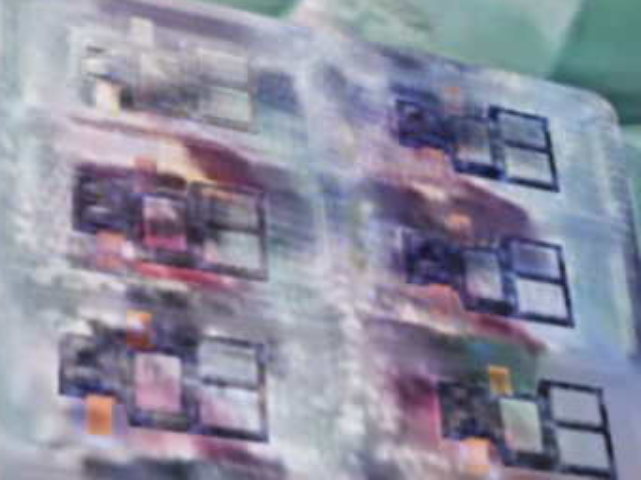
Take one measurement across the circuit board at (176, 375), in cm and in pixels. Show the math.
Physical span ≈ 9.5 cm
Opposite edges: (58, 370), (266, 380)
Apparent span = √((266 - 58)² + (380 - 370)²) = 208 px
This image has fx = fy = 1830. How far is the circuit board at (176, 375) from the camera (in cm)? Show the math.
Depth = focal length × physical span / apparent span = 1830 × 9.5 / 208 = 83.6 cm
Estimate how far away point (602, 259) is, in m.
0.969
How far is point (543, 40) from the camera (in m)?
1.119
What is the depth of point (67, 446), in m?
0.755
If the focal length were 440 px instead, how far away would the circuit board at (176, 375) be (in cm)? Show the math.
Depth = focal length × physical span / apparent span = 440 × 9.5 / 208 = 20.1 cm
